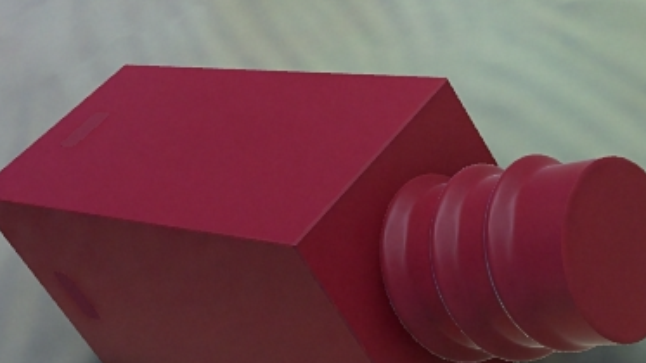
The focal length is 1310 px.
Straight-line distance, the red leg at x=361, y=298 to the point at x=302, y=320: 0.8 cm.
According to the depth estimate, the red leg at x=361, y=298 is 15.5 cm from the camera.
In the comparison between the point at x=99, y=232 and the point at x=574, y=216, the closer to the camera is the point at x=574, y=216.
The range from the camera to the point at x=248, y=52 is 28.1 cm.
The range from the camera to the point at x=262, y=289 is 15.9 cm.
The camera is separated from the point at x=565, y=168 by 14.5 cm.
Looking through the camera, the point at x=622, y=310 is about 14.2 cm away.
